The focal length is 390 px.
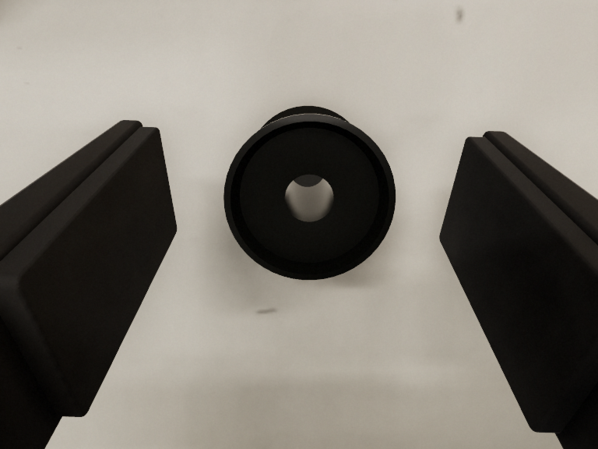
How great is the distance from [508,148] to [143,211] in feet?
0.194

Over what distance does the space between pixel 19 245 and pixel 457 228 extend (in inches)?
2.57

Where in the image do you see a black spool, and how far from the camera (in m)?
(260,225), 0.075 m

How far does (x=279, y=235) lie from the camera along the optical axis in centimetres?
7.5

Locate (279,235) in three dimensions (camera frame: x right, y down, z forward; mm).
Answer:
(-4, 2, 75)

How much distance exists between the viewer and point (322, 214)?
7.6 centimetres

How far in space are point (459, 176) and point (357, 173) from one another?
0.019 metres

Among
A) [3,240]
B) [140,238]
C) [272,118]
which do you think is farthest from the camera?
[272,118]

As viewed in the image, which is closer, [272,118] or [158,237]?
[158,237]

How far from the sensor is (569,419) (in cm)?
4.5

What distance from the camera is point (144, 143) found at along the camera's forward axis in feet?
0.205

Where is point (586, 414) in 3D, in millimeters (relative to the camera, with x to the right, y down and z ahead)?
(31, 21, 42)

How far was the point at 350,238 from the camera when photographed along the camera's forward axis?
0.247 feet

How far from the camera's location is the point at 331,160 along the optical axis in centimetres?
7.1

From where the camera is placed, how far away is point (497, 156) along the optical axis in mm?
61

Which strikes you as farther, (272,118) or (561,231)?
(272,118)

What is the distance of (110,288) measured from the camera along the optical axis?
0.172 feet
